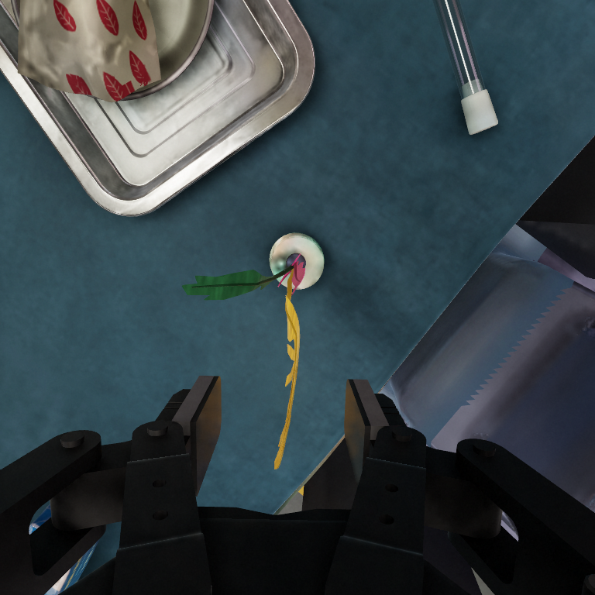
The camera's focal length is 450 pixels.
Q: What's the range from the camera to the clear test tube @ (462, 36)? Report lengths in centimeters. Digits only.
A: 27.8
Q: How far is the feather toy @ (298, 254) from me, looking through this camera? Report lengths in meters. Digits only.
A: 0.309
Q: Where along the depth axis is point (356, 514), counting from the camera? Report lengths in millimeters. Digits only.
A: 75
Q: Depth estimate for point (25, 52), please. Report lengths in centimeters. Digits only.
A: 27.6
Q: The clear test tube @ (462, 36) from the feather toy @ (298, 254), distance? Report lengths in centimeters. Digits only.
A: 17.1
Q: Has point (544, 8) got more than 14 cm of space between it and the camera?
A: yes
